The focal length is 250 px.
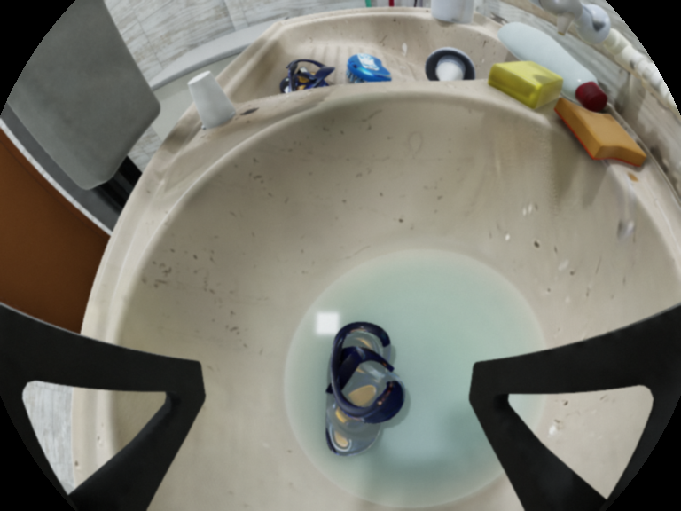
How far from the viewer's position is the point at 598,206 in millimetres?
146

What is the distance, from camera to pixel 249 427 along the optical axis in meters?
0.190

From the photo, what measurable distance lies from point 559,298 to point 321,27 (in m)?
0.681

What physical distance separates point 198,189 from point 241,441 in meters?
0.219

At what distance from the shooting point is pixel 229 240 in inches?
8.07

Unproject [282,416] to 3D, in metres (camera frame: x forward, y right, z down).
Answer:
(0.218, -0.059, 0.164)

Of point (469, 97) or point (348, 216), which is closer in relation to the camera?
point (469, 97)

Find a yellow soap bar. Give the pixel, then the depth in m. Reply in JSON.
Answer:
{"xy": [530, 76], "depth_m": 0.147}

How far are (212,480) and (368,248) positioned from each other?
27.9 cm

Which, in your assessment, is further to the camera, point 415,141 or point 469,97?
point 415,141

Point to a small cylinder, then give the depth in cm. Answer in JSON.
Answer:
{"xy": [211, 91], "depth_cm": 17.5}

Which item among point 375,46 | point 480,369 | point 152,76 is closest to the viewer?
point 480,369

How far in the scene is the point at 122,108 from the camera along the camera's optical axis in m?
0.205

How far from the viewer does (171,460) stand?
4.2 centimetres

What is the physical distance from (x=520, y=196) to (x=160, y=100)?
46.31 inches

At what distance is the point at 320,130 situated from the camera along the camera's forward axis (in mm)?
202

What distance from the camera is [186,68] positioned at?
60.1 centimetres

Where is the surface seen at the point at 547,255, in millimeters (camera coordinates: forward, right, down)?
(214, 228, 0)

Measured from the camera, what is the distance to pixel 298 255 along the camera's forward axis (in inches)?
10.32

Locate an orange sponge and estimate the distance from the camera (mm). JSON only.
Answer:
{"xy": [597, 142], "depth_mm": 113}
